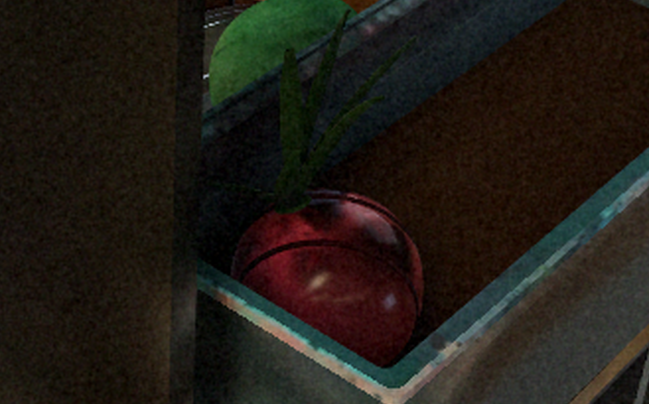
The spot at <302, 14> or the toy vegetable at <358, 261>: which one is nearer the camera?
The toy vegetable at <358, 261>.

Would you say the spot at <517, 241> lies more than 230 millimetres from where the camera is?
Yes.

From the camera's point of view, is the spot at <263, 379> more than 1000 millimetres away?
No.

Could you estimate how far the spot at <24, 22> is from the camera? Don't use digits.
Four hundred twenty-five millimetres.

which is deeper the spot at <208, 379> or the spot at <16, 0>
The spot at <208, 379>.

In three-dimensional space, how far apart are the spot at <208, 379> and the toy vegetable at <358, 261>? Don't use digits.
Forty-eight millimetres.

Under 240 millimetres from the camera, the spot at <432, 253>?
No.

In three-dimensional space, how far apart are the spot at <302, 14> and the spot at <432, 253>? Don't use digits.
One hundred seventy-three millimetres.

